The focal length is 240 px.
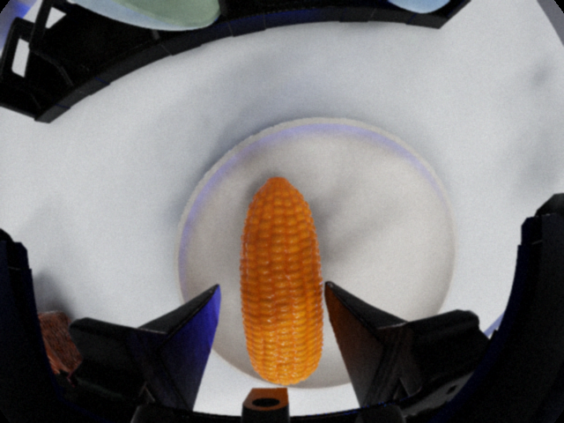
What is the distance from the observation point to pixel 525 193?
0.524 ft

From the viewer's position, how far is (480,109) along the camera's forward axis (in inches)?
5.94

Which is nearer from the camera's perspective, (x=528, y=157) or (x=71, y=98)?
(x=71, y=98)

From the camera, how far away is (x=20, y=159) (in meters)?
0.15

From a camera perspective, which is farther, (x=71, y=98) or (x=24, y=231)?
(x=24, y=231)

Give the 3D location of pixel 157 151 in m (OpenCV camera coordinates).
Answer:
(-0.093, -0.045, 0.156)

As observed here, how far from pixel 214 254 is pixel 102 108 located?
16.1 cm

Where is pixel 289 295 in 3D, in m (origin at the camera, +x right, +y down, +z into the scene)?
(0.004, 0.043, 0.117)

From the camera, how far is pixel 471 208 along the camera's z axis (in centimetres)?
16.2

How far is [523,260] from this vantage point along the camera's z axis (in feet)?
0.03

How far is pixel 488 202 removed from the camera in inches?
6.33

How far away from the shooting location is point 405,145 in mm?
129

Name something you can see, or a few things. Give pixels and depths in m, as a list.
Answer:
- corn cob (278, 236): 0.117 m

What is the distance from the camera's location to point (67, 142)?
0.15 metres

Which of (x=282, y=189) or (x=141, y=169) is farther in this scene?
(x=141, y=169)

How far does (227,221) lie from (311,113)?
94 millimetres

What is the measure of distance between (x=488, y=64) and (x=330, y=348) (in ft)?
1.03

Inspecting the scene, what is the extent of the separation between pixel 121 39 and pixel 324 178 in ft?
0.71
